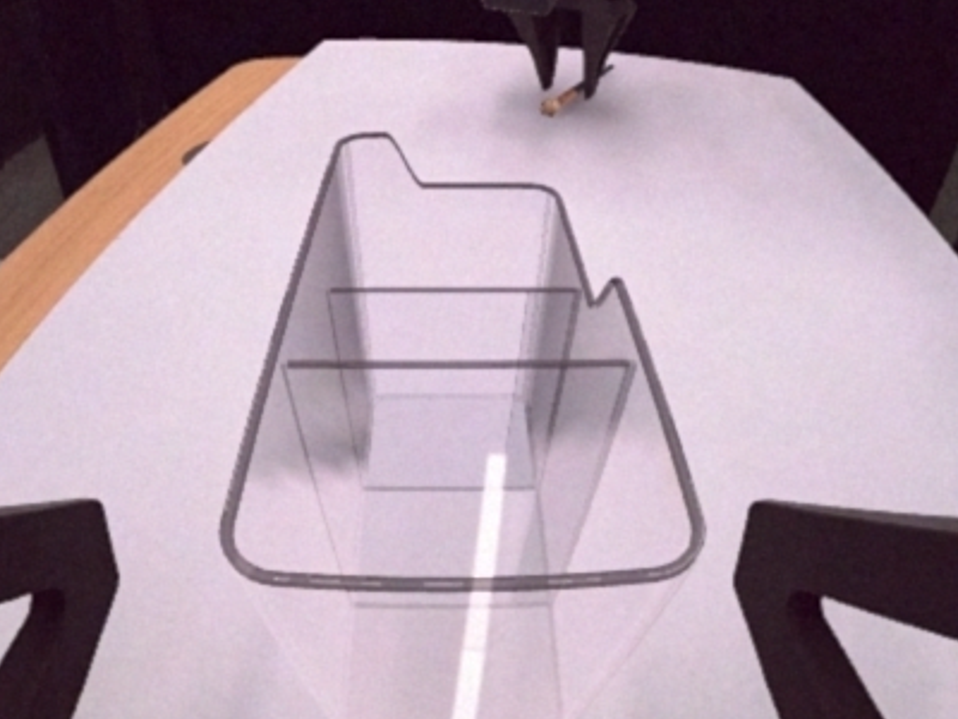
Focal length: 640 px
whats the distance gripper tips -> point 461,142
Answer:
13.9 inches
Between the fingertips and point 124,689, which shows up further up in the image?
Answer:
The fingertips
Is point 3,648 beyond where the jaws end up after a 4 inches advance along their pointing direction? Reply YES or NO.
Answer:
NO
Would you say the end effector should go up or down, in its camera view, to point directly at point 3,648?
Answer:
Down
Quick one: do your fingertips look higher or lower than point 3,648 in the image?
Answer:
Higher
